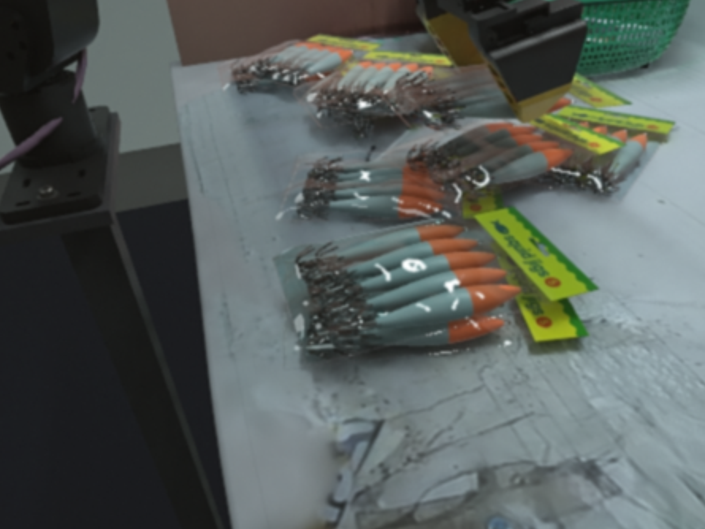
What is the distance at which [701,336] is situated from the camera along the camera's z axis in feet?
1.082

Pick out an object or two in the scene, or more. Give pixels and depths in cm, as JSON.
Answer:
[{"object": "bagged jig pack", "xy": [458, 100], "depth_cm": 41.0}]

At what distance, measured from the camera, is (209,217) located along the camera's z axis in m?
0.475

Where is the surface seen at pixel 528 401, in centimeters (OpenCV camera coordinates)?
(8.6, 6.7, 30.2)

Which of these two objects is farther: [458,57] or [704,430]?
[458,57]

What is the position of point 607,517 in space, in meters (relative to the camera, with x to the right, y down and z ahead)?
(0.104, 0.103, 0.249)

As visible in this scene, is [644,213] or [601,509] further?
[644,213]

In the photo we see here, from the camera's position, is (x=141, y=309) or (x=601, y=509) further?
(x=141, y=309)

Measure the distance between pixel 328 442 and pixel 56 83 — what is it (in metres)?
0.366

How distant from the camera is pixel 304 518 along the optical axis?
0.852ft

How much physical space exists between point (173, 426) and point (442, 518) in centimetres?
51.2

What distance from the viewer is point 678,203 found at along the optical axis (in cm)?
44.2

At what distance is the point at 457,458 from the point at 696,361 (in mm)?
140

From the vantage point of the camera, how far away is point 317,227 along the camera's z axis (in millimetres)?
452

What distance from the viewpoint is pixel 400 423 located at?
29.7 centimetres

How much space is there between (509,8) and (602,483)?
0.844 feet

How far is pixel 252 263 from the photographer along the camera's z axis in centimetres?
42.0

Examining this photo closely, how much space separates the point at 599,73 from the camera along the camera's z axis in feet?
2.136
